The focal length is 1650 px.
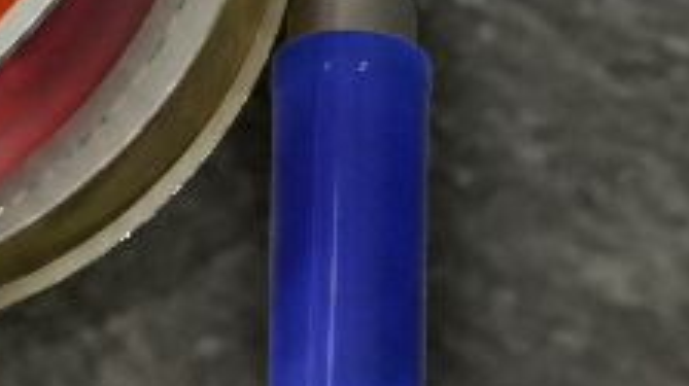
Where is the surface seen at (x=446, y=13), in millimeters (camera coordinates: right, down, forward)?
(12, -20, 187)

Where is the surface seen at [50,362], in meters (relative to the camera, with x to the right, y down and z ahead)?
(-0.032, 0.019, 0.182)

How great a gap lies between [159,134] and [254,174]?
0.047ft

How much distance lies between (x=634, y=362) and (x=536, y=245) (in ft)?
0.054

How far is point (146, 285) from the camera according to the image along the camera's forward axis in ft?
0.599

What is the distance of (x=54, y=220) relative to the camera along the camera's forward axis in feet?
0.566

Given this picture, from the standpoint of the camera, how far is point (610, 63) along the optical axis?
18.4 cm

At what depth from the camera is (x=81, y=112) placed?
0.544 feet

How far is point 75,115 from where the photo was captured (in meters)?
0.166

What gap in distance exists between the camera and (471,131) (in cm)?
18.3

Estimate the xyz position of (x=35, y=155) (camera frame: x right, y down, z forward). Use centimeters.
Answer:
(-3.1, -0.4, 16.5)

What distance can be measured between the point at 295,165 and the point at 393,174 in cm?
1.0

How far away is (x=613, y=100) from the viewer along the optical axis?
0.183 metres

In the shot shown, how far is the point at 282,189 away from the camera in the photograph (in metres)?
0.168

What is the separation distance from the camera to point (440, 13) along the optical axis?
0.615 ft
